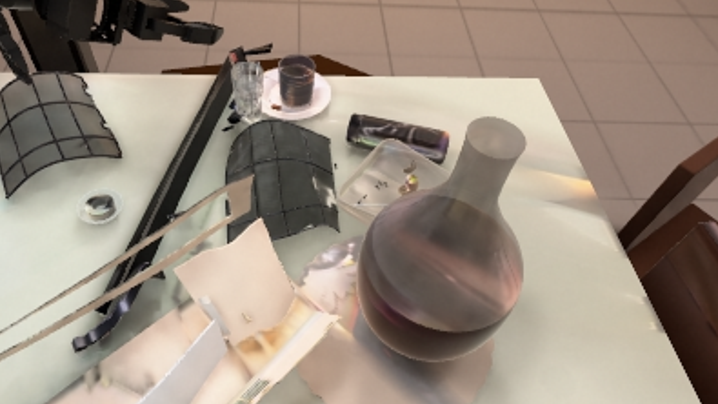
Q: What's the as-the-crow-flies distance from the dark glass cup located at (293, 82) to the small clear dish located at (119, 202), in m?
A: 0.448 meters
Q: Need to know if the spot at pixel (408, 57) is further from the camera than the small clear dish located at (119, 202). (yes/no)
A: yes
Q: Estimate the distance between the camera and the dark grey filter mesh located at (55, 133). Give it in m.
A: 1.023 meters
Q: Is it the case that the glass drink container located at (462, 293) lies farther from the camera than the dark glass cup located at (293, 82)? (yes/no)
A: no
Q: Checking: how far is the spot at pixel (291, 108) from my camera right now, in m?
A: 1.212 meters
